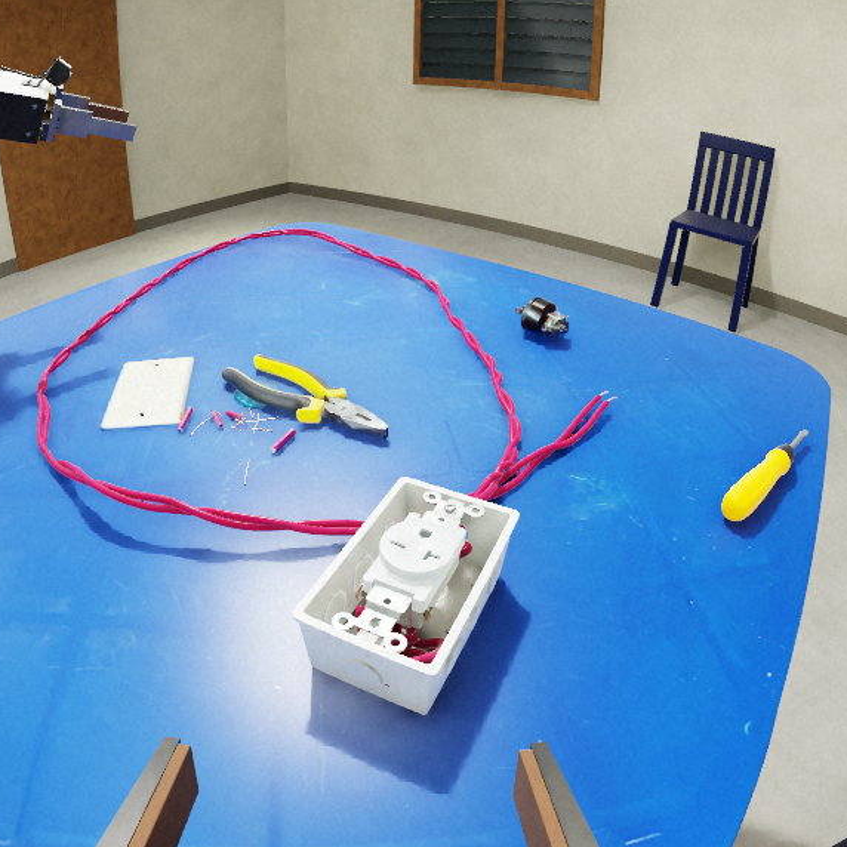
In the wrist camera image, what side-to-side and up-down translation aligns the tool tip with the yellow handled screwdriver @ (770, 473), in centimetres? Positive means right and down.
[+28.3, -1.2]
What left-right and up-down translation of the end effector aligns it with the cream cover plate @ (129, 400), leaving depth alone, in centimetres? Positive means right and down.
[-20.2, -5.3]
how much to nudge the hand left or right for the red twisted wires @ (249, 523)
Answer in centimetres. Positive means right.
-6.9
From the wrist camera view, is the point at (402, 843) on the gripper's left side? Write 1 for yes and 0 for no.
0
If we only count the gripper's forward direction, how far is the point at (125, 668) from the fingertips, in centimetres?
14.2
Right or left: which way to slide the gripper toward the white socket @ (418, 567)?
right
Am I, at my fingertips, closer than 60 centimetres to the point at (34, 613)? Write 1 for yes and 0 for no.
1
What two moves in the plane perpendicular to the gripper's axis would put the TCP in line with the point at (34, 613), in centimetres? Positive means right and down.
[-18.7, +4.8]
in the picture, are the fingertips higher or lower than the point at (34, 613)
lower
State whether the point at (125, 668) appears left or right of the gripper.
left
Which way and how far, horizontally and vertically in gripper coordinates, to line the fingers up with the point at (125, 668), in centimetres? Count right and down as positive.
[-12.1, +6.1]
